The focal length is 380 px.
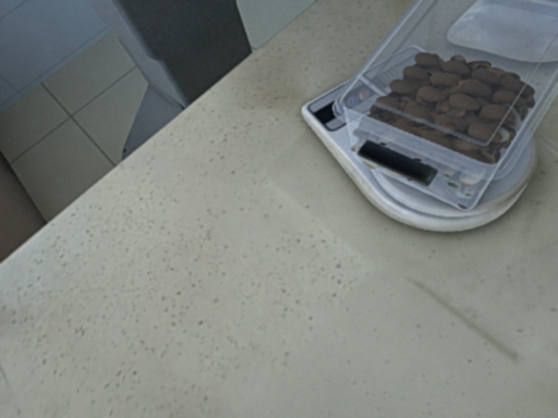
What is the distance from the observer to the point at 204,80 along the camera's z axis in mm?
662

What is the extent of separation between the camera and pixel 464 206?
11.78 inches

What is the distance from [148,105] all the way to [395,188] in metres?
0.860

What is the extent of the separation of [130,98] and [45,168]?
0.477 m

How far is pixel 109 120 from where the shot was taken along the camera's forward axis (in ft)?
5.567

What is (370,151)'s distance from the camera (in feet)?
0.949

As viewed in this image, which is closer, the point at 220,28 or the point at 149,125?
the point at 220,28

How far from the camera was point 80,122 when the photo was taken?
5.688ft

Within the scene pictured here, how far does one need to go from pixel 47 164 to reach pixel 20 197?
23.6 cm

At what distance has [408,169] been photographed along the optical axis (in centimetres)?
27.5

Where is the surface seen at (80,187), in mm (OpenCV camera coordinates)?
(-809, -86, 1542)

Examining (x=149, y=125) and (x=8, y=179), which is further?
(x=8, y=179)

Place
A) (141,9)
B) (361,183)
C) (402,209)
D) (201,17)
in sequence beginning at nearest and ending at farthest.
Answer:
(402,209) → (361,183) → (141,9) → (201,17)

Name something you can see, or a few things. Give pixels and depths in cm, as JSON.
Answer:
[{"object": "clear plastic box", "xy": [360, 133], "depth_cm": 30.3}]

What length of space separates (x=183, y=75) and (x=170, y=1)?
11.5 cm

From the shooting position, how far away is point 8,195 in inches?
54.06

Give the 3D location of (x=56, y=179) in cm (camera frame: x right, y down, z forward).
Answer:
(-93.8, -12.6, 159.6)

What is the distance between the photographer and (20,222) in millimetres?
1264
